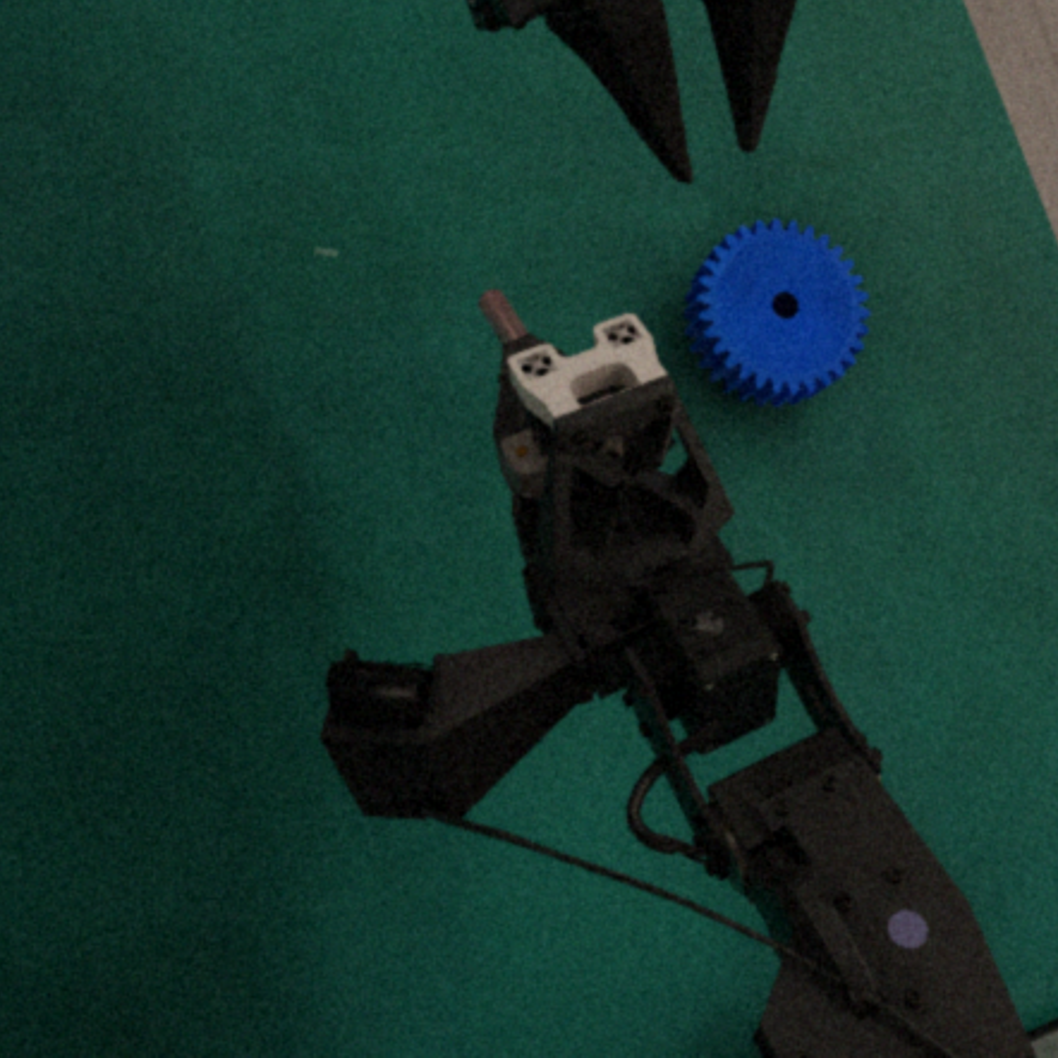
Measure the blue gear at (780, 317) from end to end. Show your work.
Real size ≈ 9.7 cm
Opposite edges: (706, 256), (844, 371)
Size in pixels = √((844 − 706)² + (371 − 256)²) = 180 px
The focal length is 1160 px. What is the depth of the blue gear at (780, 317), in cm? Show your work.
Distance = focal length × real size ÷ size in pixels = 1160 × 9.7 ÷ 180 = 62.5 cm
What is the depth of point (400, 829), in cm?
57.8
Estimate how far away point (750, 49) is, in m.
0.451
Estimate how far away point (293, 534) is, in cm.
58.9
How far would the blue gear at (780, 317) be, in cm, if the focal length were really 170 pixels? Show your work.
Distance = focal length × real size ÷ size in pixels = 170 × 9.7 ÷ 180 = 9.2 cm
